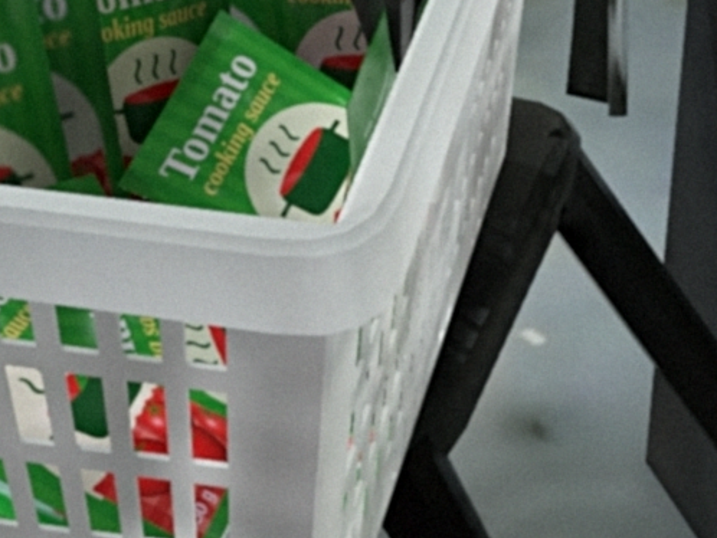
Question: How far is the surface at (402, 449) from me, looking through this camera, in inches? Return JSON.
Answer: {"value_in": 26.0}

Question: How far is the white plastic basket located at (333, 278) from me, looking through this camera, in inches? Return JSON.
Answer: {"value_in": 13.8}

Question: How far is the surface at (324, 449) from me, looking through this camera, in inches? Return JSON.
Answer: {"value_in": 16.3}

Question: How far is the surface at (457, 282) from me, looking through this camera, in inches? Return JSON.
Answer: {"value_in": 29.6}

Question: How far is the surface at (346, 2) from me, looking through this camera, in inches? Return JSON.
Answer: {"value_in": 30.3}

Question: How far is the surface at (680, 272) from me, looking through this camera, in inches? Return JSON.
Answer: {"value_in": 42.4}

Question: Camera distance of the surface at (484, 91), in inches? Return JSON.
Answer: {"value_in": 26.6}

